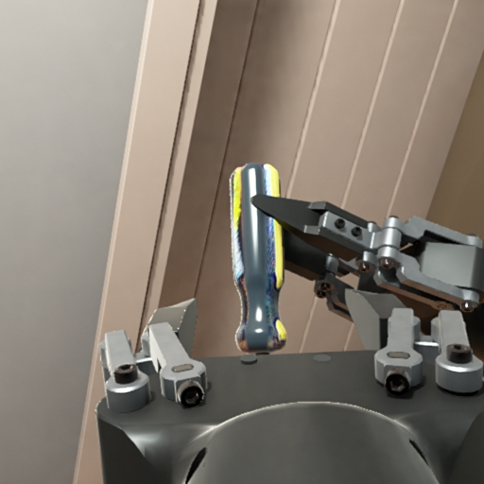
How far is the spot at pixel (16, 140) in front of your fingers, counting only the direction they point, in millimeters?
It's 78 millimeters.
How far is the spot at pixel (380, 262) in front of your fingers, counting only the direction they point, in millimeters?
It's 19 millimeters.
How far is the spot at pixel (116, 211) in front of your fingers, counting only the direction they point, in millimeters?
It's 121 millimeters.
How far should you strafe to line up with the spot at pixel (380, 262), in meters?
Just about 0.055 meters right.
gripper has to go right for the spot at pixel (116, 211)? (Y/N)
N
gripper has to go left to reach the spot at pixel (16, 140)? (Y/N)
Y
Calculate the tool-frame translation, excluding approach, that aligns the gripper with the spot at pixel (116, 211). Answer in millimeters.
Go 101 millimeters left and 25 millimeters up.
